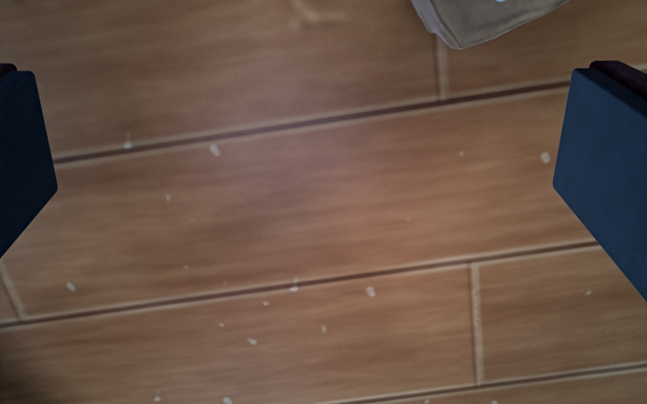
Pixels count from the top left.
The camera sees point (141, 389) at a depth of 62.2 cm.
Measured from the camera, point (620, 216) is 7.8 cm away.
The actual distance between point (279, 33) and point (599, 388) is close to 47.2 cm.
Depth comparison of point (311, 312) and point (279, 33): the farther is point (311, 312).
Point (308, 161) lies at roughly 51.6 cm from the camera.
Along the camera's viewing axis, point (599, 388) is 63.3 cm out.
